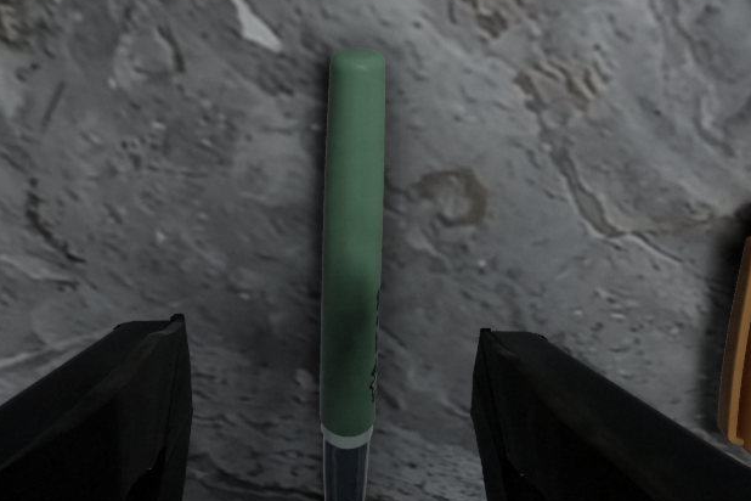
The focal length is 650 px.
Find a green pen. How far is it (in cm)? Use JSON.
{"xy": [351, 111], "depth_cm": 10.7}
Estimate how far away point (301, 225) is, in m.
0.128
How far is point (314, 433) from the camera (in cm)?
15.0
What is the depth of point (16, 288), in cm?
13.6
